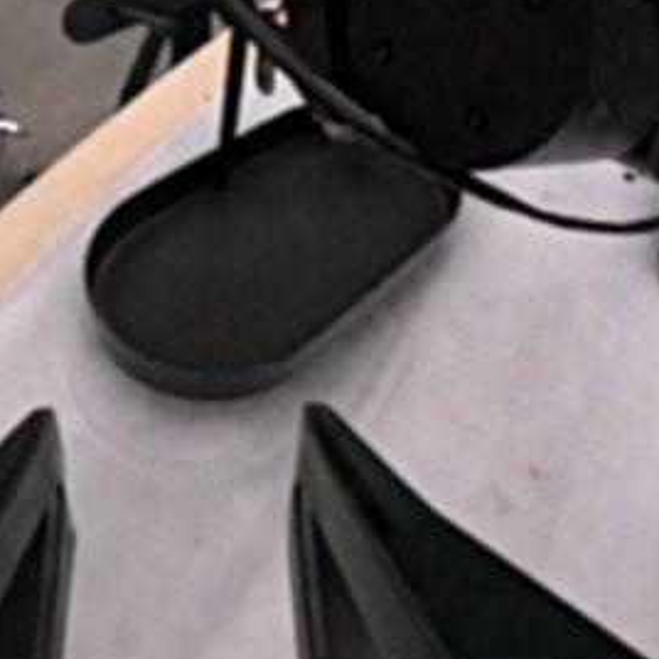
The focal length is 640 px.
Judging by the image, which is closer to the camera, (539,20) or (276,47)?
(539,20)

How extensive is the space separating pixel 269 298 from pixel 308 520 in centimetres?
30.7

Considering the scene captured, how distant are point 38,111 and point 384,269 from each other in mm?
1374

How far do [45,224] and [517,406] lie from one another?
1.148ft

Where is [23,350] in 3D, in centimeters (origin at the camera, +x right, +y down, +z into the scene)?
(-17.8, 1.2, 34.5)

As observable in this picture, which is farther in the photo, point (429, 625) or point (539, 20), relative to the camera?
point (539, 20)

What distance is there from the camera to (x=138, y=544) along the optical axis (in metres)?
0.30

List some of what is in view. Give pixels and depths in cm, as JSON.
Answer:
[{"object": "black tray stand", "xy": [266, 259], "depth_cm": 41.6}]

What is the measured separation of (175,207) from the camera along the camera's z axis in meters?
0.43

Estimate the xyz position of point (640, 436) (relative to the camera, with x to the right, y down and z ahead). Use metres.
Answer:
(0.213, 0.068, 0.397)

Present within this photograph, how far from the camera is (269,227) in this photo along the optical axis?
433 millimetres

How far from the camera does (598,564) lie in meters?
0.34

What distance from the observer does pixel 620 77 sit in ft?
0.36

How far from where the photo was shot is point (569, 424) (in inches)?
15.40

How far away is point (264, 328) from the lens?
383 millimetres

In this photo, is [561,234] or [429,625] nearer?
[429,625]

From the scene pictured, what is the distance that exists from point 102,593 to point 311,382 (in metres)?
0.17

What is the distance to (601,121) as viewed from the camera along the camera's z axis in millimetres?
115
